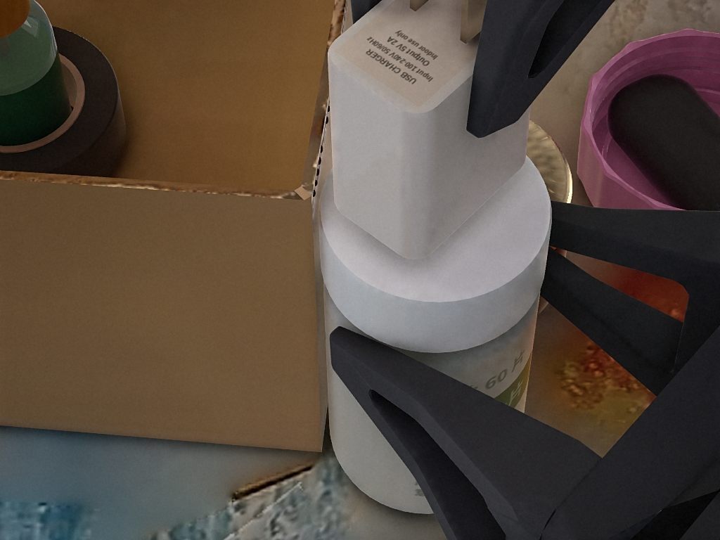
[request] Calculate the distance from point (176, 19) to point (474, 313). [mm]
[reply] 209 mm
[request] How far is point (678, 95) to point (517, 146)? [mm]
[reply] 159 mm
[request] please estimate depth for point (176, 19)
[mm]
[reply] 554 mm
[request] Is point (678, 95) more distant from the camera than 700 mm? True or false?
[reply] False
